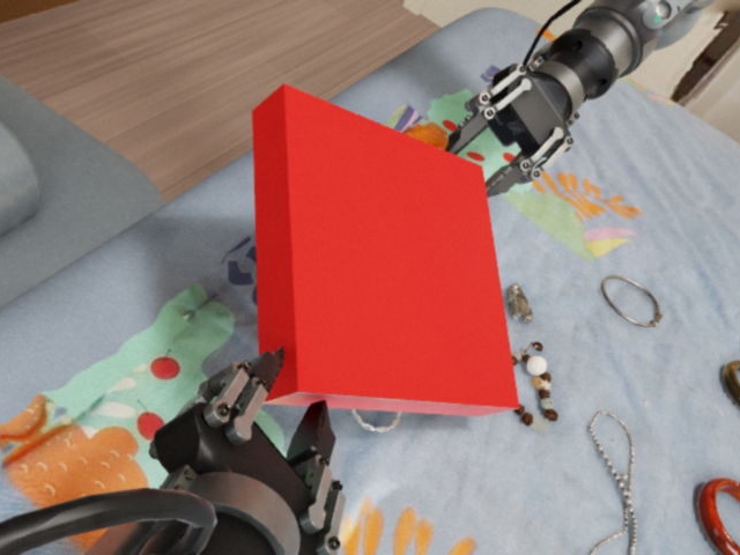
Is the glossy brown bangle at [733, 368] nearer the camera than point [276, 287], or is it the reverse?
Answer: point [276, 287]
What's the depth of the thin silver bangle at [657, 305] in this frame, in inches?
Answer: 29.6
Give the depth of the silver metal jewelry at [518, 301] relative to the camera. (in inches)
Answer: 26.6
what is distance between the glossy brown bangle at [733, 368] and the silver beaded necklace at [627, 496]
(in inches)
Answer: 9.5
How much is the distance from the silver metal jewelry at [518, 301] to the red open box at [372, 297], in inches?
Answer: 10.8
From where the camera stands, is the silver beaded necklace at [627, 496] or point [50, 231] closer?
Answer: silver beaded necklace at [627, 496]
